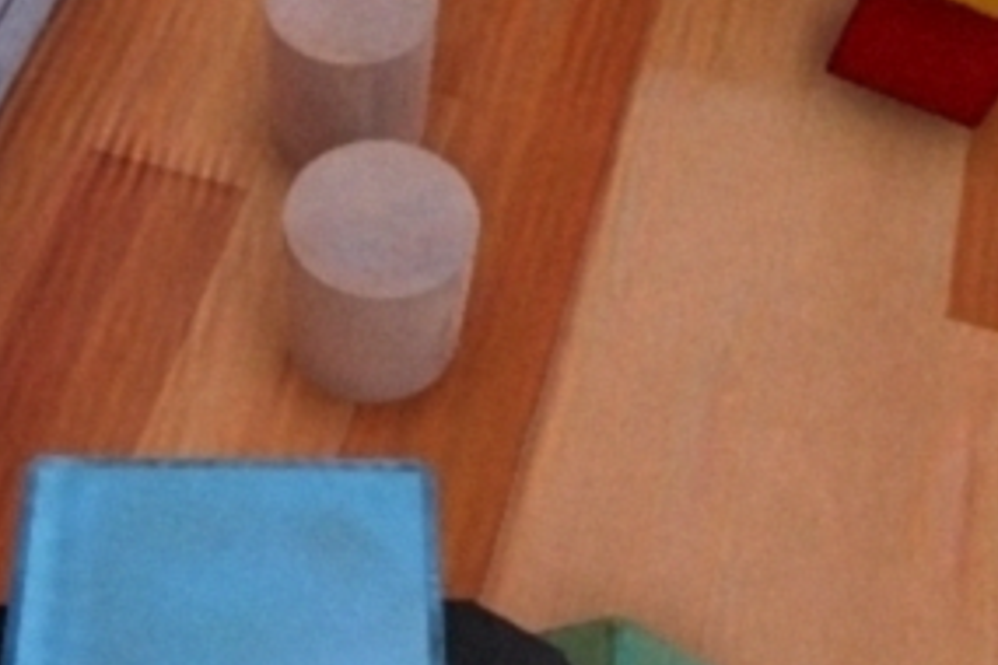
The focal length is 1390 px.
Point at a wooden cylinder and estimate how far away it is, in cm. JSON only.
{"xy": [369, 334], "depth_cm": 20.7}
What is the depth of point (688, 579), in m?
0.211
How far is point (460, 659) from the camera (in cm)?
10.1
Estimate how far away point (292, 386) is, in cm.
22.7
